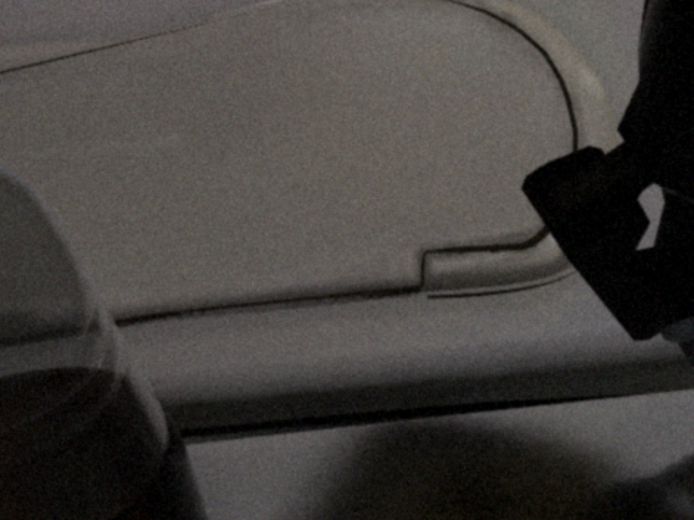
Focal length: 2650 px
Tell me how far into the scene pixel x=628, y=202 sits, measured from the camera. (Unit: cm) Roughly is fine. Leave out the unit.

66

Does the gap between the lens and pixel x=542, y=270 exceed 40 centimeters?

yes

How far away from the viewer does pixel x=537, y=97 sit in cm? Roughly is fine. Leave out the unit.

87

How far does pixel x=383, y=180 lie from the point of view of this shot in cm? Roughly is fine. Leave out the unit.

85

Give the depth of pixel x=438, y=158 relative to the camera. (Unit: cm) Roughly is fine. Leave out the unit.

86

